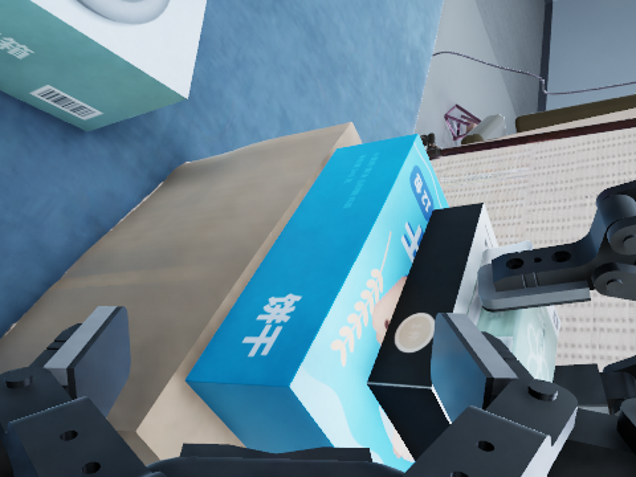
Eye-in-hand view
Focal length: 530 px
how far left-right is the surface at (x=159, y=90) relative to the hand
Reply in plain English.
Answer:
7 cm left.
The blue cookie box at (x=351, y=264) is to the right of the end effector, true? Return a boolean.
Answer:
true
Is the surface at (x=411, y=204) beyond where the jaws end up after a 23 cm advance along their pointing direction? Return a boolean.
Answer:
false
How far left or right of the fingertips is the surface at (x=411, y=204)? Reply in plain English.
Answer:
Around 6 cm right.
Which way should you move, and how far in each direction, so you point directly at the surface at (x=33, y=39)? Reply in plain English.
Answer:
Move 12 cm left and 9 cm up to align with the surface at (x=33, y=39).
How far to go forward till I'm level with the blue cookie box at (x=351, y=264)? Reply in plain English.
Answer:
It's 6 cm.
